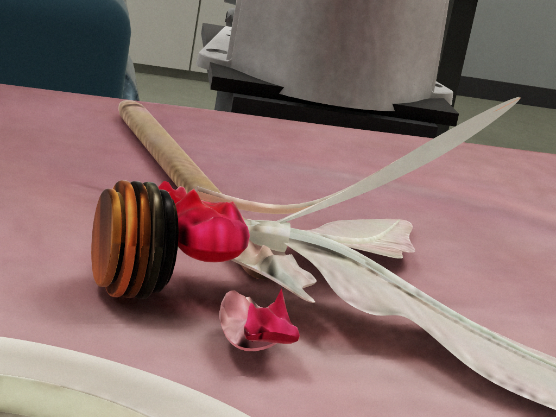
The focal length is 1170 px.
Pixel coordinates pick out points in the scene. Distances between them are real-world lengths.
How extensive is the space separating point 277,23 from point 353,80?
65mm

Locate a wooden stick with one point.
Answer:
[188, 171]

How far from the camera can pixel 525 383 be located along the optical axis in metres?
0.398

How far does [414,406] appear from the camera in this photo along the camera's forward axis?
1.256ft

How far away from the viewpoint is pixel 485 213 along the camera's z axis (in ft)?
1.998

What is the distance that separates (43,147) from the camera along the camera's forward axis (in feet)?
1.911

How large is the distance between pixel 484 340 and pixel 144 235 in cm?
12.8

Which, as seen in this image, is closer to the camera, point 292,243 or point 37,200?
point 292,243

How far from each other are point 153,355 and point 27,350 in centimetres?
5.6

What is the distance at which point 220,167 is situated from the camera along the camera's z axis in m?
0.604

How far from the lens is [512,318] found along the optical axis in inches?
18.63

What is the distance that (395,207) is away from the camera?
0.591 m

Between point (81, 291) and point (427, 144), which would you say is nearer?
point (81, 291)

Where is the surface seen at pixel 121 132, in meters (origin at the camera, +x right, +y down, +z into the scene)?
(-0.084, -0.041, 0.634)

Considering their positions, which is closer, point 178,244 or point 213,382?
point 213,382

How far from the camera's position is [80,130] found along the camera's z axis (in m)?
0.625

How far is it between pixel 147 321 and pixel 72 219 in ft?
0.328

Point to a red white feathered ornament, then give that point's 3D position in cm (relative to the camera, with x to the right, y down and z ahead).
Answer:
[164, 215], at (-4.0, 0.2, 41.2)

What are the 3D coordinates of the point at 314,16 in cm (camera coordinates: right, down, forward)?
(2.4, -12.7, 77.5)
